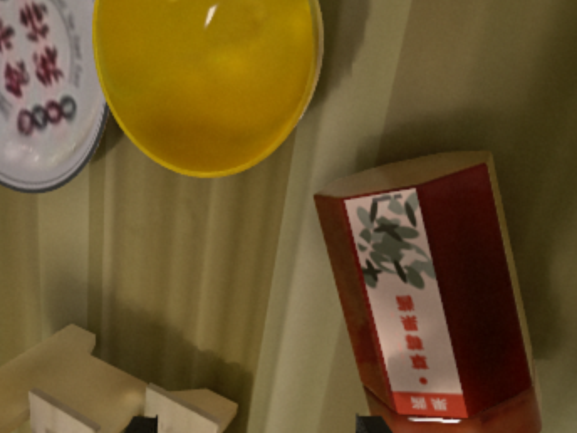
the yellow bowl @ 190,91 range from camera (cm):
27
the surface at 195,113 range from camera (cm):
27
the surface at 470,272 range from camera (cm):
19
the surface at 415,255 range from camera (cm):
19
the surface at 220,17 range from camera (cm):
26
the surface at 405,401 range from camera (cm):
20
